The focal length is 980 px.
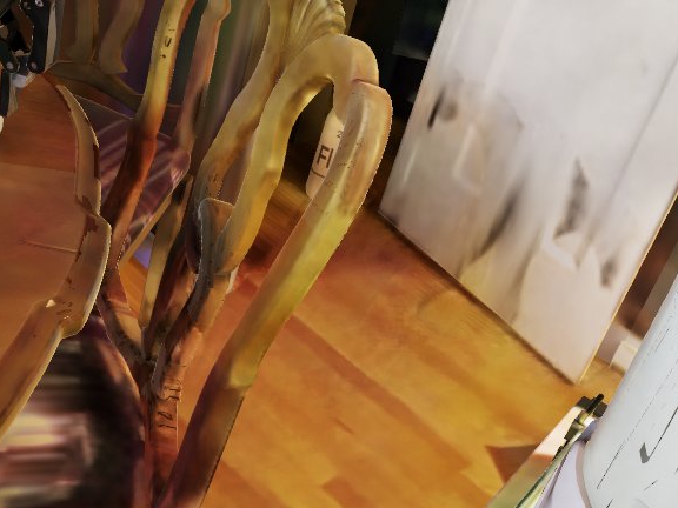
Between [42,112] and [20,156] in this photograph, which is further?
[42,112]

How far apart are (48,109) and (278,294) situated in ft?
1.085

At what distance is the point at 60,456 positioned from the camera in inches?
36.68

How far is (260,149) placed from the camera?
33.40 inches

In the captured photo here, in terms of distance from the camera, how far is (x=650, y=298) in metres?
2.113

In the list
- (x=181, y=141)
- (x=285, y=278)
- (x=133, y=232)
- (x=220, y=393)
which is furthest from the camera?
(x=181, y=141)

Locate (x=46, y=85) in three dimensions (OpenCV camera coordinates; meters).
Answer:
(-0.280, -0.162, 0.935)

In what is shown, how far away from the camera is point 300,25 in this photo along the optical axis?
84.3 centimetres

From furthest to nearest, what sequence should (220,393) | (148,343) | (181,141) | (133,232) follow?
(181,141) → (133,232) → (148,343) → (220,393)

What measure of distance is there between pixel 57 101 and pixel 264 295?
32.8 cm

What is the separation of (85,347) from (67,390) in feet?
0.262

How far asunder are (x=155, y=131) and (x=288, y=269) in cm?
41.1

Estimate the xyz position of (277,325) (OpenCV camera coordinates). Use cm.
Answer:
(-4.6, 5.3, 73.8)

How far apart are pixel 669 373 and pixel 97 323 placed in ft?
3.036

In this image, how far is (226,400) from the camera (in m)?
0.787

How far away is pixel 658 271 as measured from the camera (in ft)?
6.849

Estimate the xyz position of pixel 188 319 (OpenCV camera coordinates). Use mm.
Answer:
(-141, 61, 919)

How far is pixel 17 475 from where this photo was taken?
896 millimetres

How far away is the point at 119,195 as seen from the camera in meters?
1.066

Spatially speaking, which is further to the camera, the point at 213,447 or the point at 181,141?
the point at 181,141

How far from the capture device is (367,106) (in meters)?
0.684

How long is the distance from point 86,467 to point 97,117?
0.763 metres

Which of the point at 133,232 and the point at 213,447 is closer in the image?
the point at 213,447
